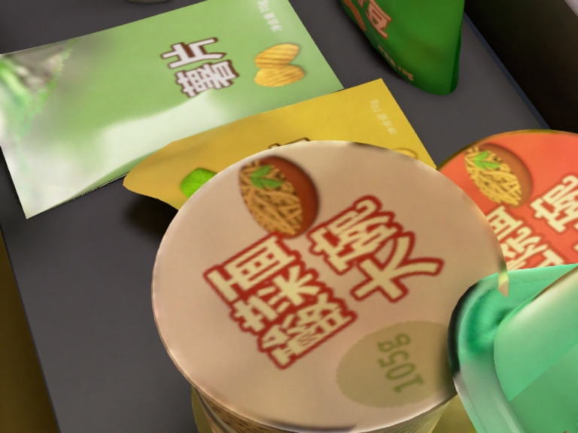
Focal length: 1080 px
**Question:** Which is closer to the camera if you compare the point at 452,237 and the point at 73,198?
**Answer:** The nearer one is the point at 452,237.

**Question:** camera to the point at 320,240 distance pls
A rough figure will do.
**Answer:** Somewhere near 45 centimeters.

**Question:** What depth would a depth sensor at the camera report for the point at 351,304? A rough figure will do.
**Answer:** Approximately 43 centimeters.

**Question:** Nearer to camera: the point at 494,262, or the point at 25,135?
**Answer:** The point at 494,262 is in front.

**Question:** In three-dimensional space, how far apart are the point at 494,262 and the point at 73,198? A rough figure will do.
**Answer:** Estimated: 35 centimeters.

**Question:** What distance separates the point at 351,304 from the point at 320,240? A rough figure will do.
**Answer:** My estimate is 3 centimeters.

